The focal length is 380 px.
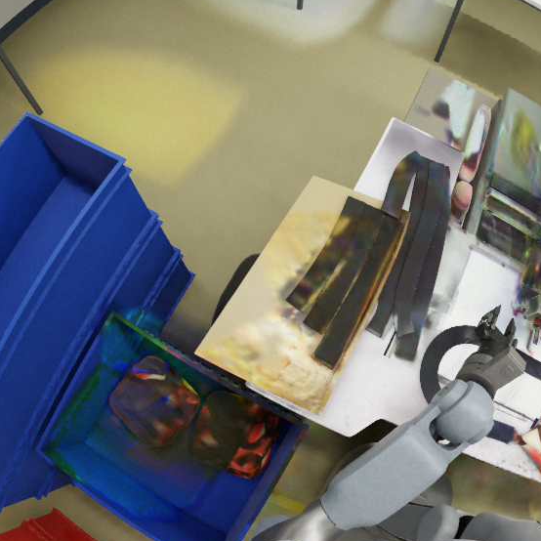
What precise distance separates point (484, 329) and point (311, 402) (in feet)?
1.46

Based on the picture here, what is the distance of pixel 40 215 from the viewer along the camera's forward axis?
4.148 ft

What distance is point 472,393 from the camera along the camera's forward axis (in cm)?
46.2

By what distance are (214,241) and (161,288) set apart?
487 mm

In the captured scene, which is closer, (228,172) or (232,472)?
(232,472)

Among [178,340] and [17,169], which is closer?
[17,169]

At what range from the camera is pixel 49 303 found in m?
0.91

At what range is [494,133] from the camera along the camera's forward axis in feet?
3.71

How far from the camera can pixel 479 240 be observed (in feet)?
3.27

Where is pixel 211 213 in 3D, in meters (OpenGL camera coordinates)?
(-0.321, 0.308, -2.012)

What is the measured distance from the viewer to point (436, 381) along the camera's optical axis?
874 mm

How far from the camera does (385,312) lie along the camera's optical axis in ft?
3.07

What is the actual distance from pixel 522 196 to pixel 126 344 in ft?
4.83

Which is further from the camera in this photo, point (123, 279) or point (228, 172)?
point (228, 172)

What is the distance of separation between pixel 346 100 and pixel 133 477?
7.920ft

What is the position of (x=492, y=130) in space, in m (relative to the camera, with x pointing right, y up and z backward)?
(0.811, 0.498, -1.141)

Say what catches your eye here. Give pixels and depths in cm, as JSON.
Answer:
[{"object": "cardboard sheet", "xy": [239, 345], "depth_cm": 91.5}, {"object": "bag", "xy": [236, 444], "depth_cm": 128.3}, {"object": "straps", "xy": [338, 268], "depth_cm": 96.4}]

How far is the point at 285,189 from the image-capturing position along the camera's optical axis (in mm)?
2052
